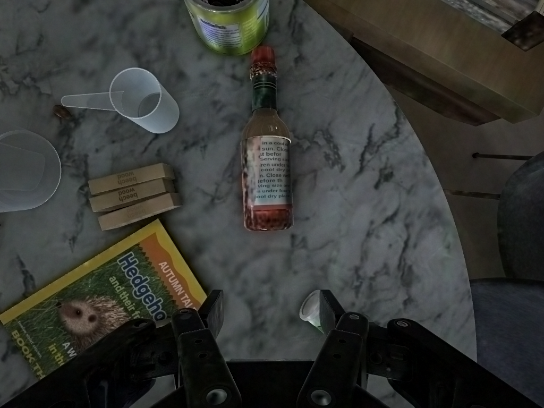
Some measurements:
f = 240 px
Q1. Tell which is farther away: point (6,7) or the red sauce bottle at (262,164).
A1. point (6,7)

Q2. Please verify whether the lens is less than 14 centimetres from the round container at (224,23). Reply YES or NO.
A2. NO

Q3. If you measured straight from the red sauce bottle at (262,164) to the round container at (224,23) with a ruler, what would you get in centimeters?
A3. 13.3 centimetres

Q4. Tell me the distance between the camera and the wooden block at (167,173). Measure in centimeters.
A4. 24.8 centimetres

Q5. How far off is the white measuring scoop at (130,90) from whoever took this picture in centimeters?
A5. 24.2 centimetres

Q6. Camera-to-point (286,2) range in centimeters?
A6. 27.1 centimetres

Q7. What distance is point (258,406) from the camera at in centimeters?
A7. 6.5 centimetres

Q8. Find the depth of point (30,332). Measure in centimeters.
A8. 25.5 centimetres

